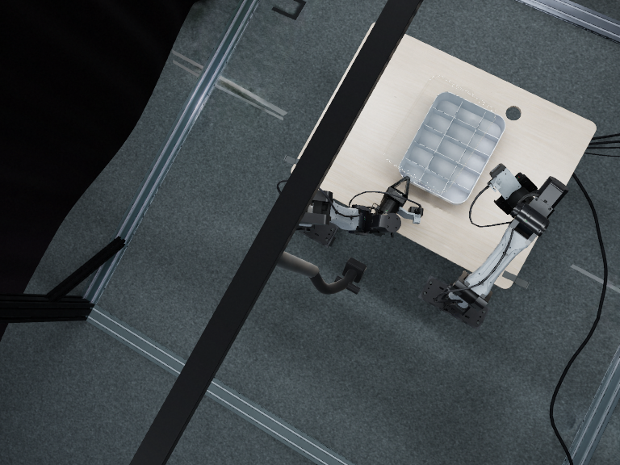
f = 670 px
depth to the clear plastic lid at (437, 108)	2.06 meters.
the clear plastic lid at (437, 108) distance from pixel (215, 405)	1.54 meters.
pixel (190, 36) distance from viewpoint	3.01 meters.
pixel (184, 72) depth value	2.99 meters.
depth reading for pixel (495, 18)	2.81 meters.
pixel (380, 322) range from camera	2.74 meters.
